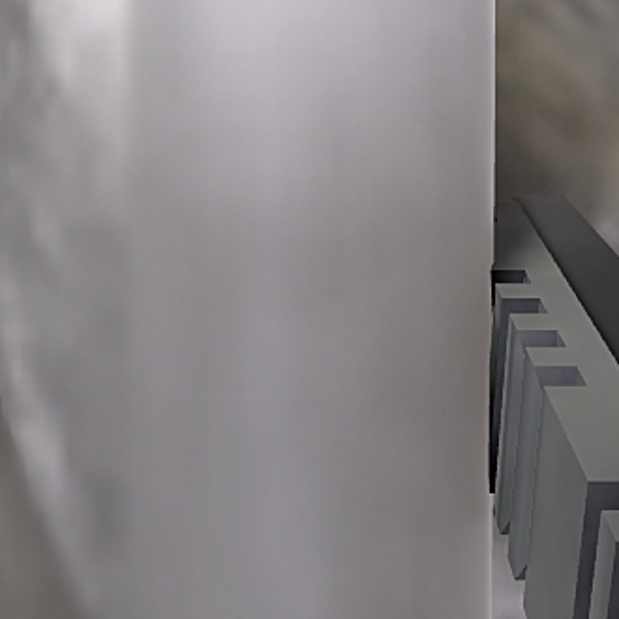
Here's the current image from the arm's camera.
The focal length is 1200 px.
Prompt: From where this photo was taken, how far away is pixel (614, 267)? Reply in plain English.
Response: I'd say 0.069 m.

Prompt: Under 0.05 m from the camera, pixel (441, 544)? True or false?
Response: False.

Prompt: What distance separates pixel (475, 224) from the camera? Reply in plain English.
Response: It's 0.064 m away.

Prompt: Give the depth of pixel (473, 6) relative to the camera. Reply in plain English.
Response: Its depth is about 0.063 m.

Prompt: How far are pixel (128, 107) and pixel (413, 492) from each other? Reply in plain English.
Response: Just about 0.024 m.

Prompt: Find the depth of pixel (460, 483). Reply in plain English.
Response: The camera is 0.064 m from pixel (460, 483).

